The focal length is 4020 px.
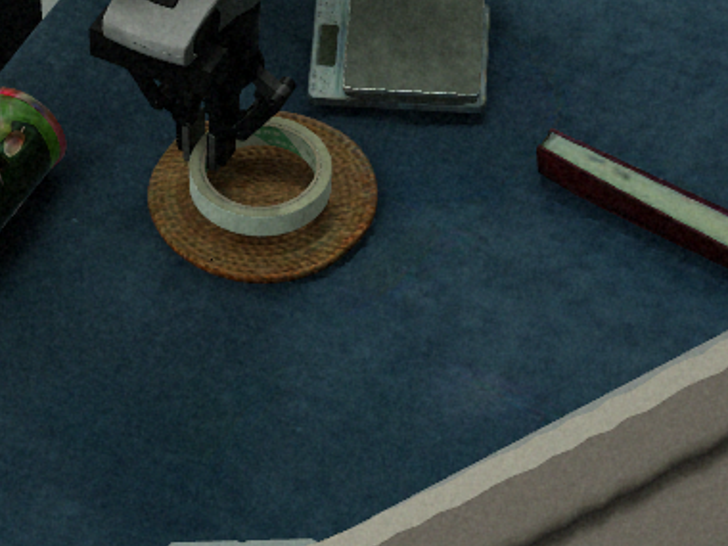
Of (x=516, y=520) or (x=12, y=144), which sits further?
(x=12, y=144)

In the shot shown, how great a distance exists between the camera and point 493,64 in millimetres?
2911

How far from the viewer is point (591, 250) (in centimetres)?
279.4

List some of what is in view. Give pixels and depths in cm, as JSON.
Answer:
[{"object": "digital scale", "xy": [393, 25], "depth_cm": 290.6}, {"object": "white tape roll", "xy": [253, 219], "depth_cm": 275.6}]

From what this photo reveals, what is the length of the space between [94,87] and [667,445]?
1.51m

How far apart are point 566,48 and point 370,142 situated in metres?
0.17

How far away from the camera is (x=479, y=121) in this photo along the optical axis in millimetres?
2873

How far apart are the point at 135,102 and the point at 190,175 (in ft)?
0.40

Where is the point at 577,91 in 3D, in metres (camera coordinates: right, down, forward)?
(0.154, -0.131, 2.895)

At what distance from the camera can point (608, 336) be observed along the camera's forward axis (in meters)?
2.74

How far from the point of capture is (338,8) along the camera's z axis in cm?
292.9

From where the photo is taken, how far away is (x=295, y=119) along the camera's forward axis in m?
2.86

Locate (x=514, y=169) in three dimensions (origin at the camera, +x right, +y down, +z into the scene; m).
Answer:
(0.106, -0.073, 2.843)

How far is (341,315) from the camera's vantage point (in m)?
2.75

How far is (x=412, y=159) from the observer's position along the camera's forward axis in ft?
9.34

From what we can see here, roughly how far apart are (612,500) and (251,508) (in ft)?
4.05

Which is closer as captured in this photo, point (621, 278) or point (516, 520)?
point (516, 520)
